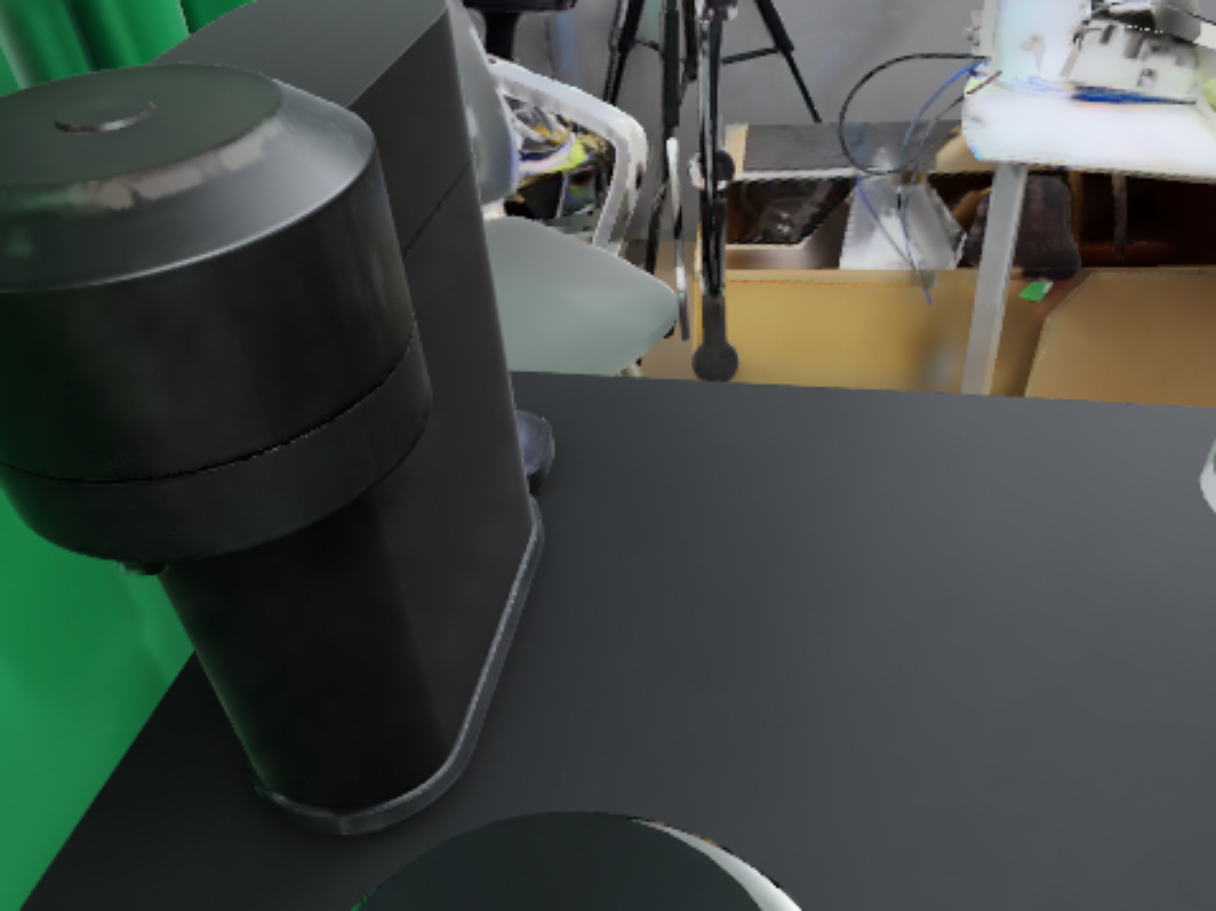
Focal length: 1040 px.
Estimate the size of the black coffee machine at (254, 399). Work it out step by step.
True size: about 31.5 cm
Edges: (130, 66), (412, 818)
Size in pixels = sqrt((412 - 130)^2 + (818 - 66)^2) = 803 px
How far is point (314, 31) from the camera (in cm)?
41.2
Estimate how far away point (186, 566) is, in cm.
37.9
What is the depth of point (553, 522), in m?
0.648
